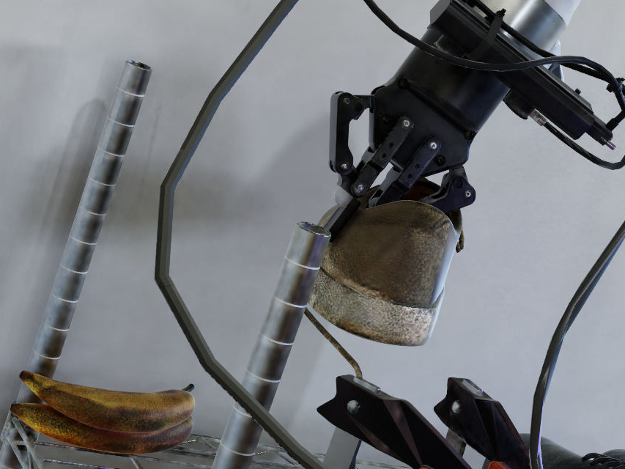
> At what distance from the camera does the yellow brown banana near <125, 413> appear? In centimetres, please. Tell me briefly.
Depth: 146 centimeters.
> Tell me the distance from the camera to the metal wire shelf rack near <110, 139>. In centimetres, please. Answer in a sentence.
I'd estimate 145 centimeters.
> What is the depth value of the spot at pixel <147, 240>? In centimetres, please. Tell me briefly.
Estimated at 155 centimeters.
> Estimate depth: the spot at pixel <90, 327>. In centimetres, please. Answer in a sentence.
It's roughly 155 centimeters from the lens.
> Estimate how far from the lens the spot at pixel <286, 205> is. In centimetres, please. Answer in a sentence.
I'd estimate 159 centimeters.
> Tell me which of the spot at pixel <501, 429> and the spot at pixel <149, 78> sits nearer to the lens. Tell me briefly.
Looks like the spot at pixel <501, 429>.
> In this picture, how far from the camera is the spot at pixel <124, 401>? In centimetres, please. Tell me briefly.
Roughly 147 centimeters.
